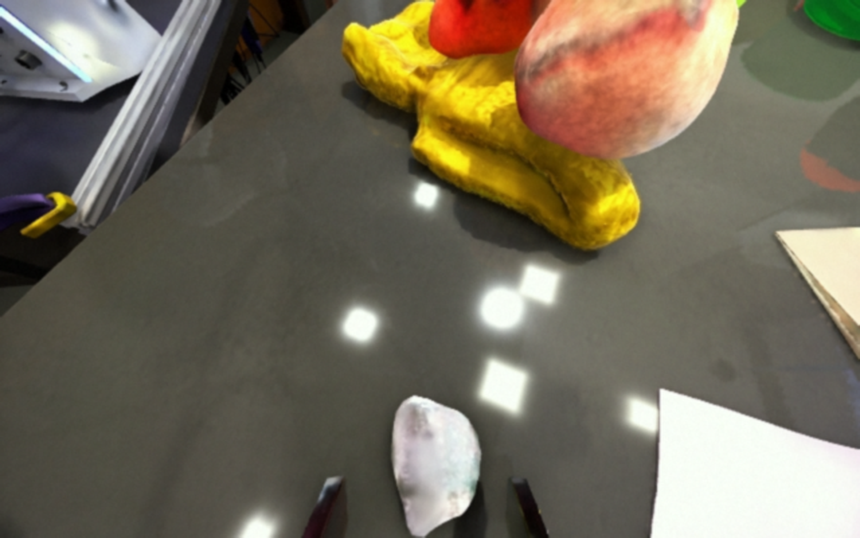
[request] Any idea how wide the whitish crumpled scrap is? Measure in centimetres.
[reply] 4.2
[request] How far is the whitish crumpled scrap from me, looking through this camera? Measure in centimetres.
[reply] 12.4
